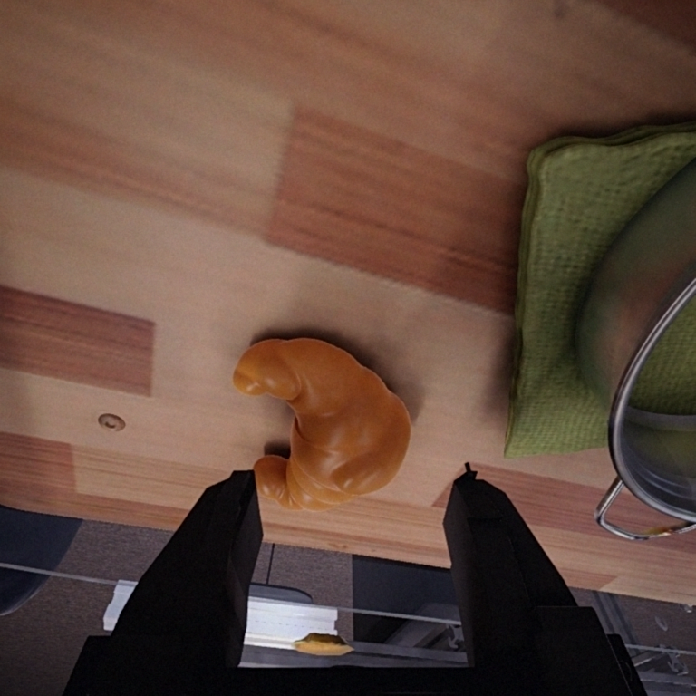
(1) what is distance between the silver metal pot at (662,476) and the green cloth at (577,236)
In metres, please. Number only.
Solution: 0.062
(2) Depth reading at the point at (558,346)? In metres, please. Number only.
Solution: 0.101
(3) Tell me how far into the scene the orange croissant at (336,414) sits, measured from the camera. In metres, please. Number only.
Solution: 0.106
(4) Please determine how far apart the point at (558,346) and the point at (343,484) are. In metres, please. Number only.
Solution: 0.065
